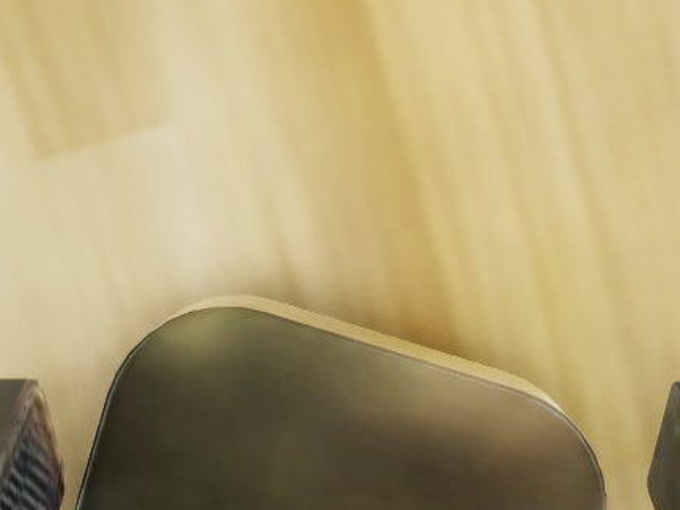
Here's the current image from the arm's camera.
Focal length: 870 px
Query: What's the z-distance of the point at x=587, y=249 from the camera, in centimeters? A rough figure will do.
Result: About 15 cm.
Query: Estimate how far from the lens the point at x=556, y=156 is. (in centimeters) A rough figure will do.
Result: About 15 cm from the camera.
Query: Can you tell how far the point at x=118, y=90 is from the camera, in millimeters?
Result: The depth is 153 mm.
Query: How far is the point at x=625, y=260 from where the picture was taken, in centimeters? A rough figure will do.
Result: 15 cm from the camera.
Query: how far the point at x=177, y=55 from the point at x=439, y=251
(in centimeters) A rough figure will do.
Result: ~6 cm
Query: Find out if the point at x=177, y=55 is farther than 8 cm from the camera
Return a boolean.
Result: true
